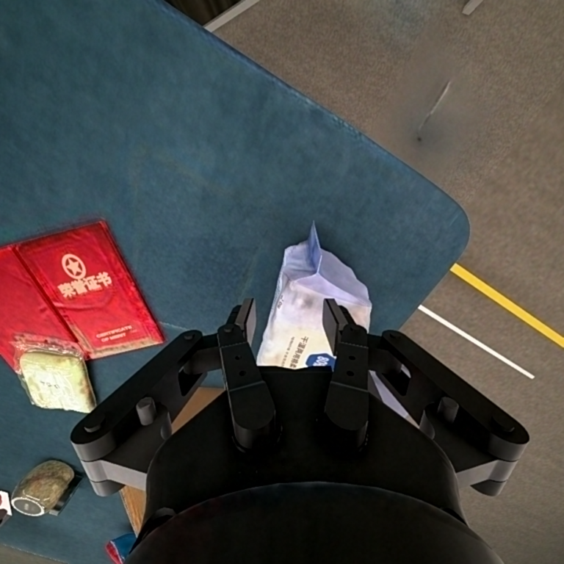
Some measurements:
What is the depth value of the spot at (119,316)? Give it in m. Digits only.
=> 0.380
Which sits in front relative to the camera, the jar near (52,483) or the pale yellow packet near (52,381)?
=> pale yellow packet
What's the camera's distance to the spot at (271,280)? Give it in m. Digits only.
=> 0.355
